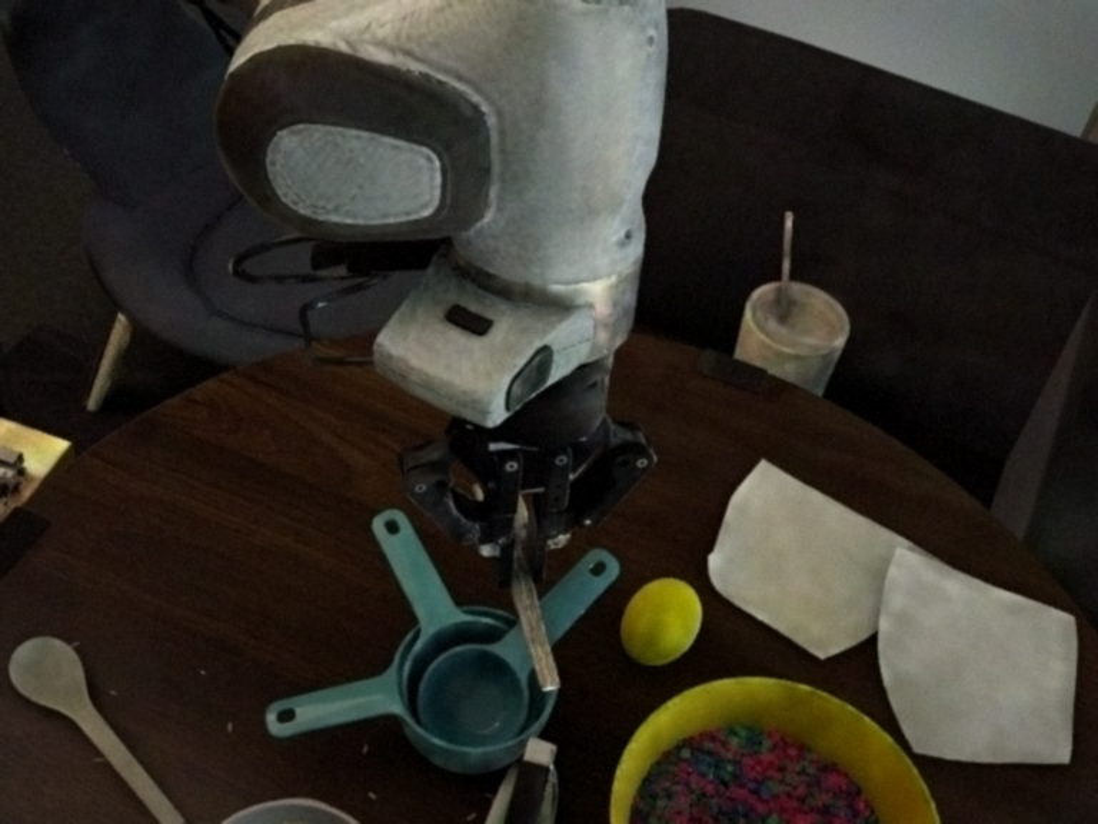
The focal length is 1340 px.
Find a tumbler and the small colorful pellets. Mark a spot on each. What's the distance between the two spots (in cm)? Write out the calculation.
Tumbler: pixel (781, 334), depth: about 175.2 cm
Small colorful pellets: pixel (701, 774), depth: about 73.8 cm
Offset across the image: about 37.3 cm
Depth offset = 175.2 - 73.8 = 101.4 cm
Distance = sqrt(offset across the image^2 + depth offset^2) = sqrt(37.3^2 + 101.4^2) = 108.0 cm
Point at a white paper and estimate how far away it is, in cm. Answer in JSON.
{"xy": [838, 551], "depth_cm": 90.0}
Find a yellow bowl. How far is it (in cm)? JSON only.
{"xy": [915, 806], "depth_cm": 72.0}
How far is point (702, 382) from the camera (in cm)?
99.4
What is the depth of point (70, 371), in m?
2.349
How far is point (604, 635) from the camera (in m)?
0.837
